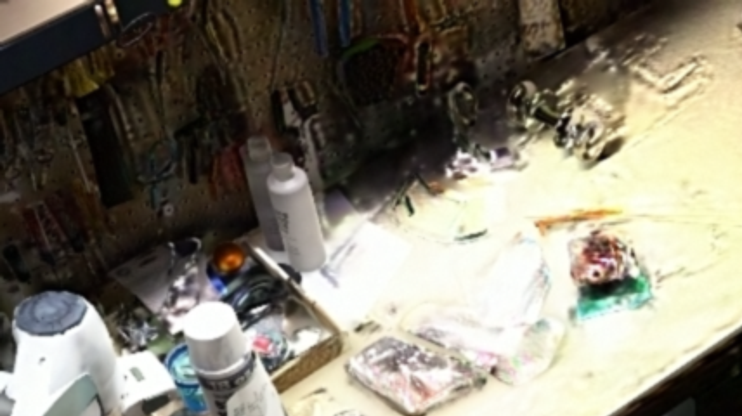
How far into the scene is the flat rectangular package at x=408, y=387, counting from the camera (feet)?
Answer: Depth: 7 feet.
